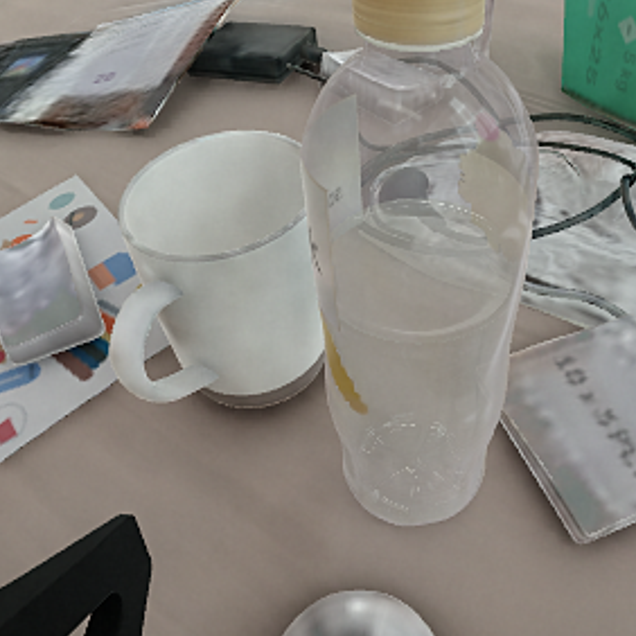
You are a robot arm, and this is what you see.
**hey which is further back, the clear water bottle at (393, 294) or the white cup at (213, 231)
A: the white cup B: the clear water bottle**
A

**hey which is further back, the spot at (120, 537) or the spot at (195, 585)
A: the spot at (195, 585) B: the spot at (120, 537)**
A

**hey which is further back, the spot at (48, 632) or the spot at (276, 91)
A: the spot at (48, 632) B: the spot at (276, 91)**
B

